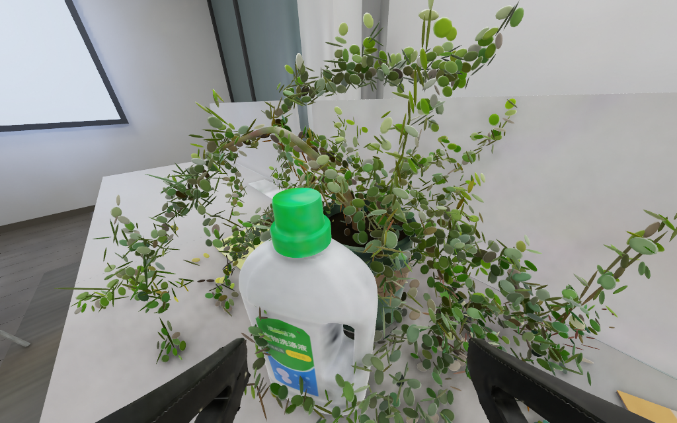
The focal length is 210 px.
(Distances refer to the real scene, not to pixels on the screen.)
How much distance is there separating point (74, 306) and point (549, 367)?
69.1 centimetres

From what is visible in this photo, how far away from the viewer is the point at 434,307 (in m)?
0.194

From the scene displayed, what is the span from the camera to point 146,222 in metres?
0.635

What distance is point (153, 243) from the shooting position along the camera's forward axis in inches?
12.97

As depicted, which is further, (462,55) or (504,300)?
(504,300)

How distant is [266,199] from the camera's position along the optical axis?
76.3 cm

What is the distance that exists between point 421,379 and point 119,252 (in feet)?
2.271

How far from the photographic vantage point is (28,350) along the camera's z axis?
102.2 centimetres

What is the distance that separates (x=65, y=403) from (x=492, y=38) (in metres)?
0.635

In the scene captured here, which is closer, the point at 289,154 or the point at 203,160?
the point at 203,160

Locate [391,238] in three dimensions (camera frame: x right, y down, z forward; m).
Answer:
(0.045, 0.023, 0.175)

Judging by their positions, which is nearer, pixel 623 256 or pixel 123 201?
pixel 623 256

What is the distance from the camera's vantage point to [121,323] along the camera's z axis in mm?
340

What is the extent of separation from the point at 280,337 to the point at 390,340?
0.318 ft

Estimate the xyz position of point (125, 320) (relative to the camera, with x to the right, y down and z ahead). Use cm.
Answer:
(-35.1, 18.1, 34.4)

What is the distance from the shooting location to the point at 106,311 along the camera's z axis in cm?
36.1

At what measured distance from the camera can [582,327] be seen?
0.180 metres
